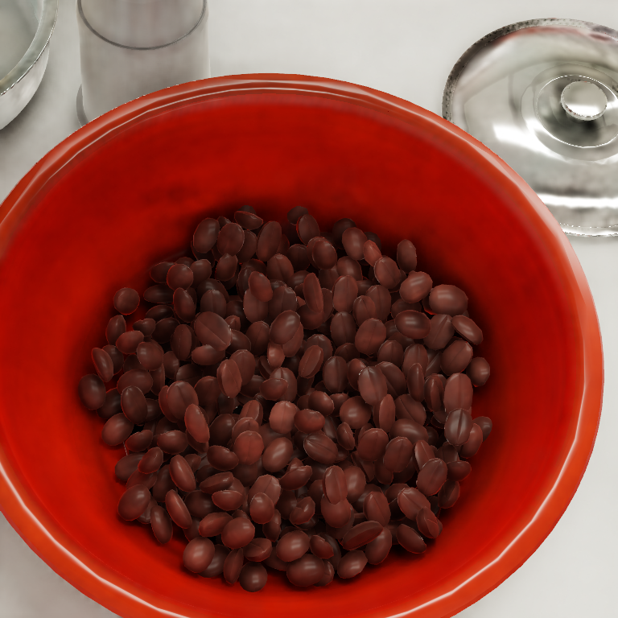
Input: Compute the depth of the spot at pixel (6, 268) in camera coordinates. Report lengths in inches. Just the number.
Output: 12.7
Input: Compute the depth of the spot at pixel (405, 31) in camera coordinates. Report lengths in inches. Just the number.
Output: 17.3
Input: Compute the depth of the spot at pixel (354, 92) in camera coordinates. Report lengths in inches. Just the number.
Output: 14.0
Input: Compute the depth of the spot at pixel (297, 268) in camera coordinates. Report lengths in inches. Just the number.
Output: 14.9
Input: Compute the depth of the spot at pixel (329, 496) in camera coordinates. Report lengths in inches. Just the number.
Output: 12.8
